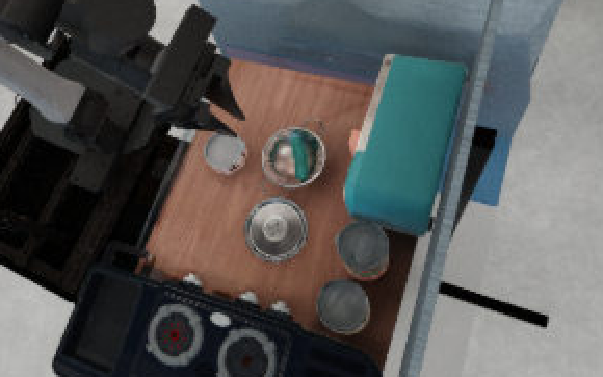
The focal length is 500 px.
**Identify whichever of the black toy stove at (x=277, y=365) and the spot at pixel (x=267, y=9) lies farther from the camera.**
The spot at pixel (x=267, y=9)

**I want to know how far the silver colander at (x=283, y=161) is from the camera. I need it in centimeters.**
79.8cm

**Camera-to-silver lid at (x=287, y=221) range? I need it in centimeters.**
77.4cm

